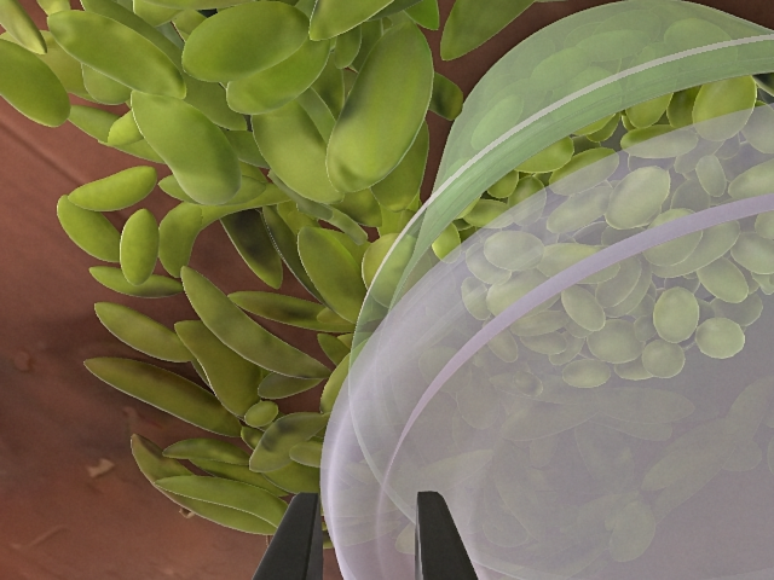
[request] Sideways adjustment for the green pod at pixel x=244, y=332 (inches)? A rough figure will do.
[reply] left: 1
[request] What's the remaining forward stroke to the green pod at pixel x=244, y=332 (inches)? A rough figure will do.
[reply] 3
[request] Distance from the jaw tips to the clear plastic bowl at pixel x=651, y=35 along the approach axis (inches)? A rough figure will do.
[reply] 2
